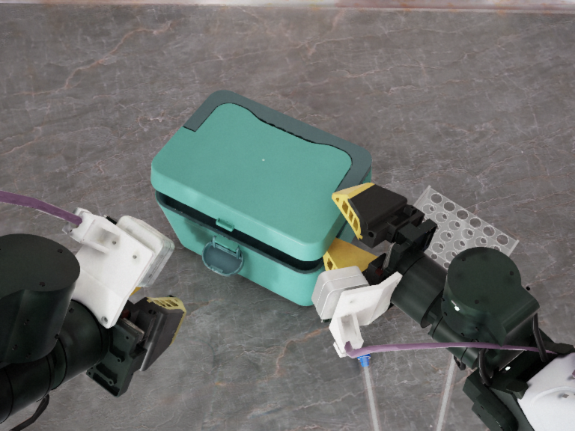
Q1. how far is it the spot at 157,298 to the clear test tube seen at 374,425
A. 0.734 metres B. 0.326 metres C. 0.489 metres D. 0.217 metres
A1. B

Q2. Which of these two is further from the camera: the spot at 157,242, the clear test tube seen at 374,425?
A. the clear test tube seen at 374,425 B. the spot at 157,242
A2. A

Q3. What is the distance between the camera and the spot at 157,298?
A. 1.082 metres B. 0.558 metres
A3. B

Q4. Check: the green box seen at 221,176 nearer than 0.47 metres to camera?
A. No B. Yes
A4. A

Q5. Do you think the spot at 337,211 or the spot at 346,346 is closer to the camera?
A. the spot at 337,211 B. the spot at 346,346
A5. B

Q6. Camera distance of the spot at 163,53?
A. 1.016 metres B. 2.455 metres C. 1.579 metres
A6. A

Q7. Estimate the camera's range to the spot at 175,353.
A. 1.542 metres B. 0.809 metres C. 0.424 metres
A7. B

Q8. From the camera, how far is the spot at 121,140?
A. 0.948 metres B. 0.265 metres C. 0.405 metres D. 0.620 metres
A8. A

